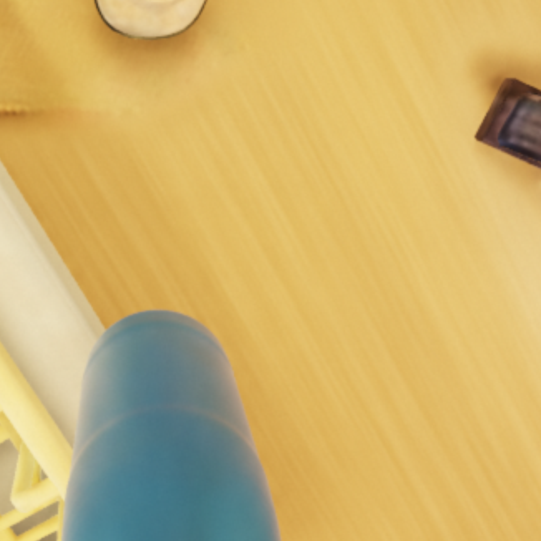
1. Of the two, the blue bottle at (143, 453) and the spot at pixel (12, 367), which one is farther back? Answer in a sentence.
Looking at the blue bottle at (143, 453) and the spot at pixel (12, 367), the one further back is the spot at pixel (12, 367).
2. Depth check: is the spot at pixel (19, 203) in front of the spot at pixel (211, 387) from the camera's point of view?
no
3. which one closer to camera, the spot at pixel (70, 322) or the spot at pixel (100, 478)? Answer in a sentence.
Of the spot at pixel (70, 322) and the spot at pixel (100, 478), the shallower in depth is the spot at pixel (100, 478).
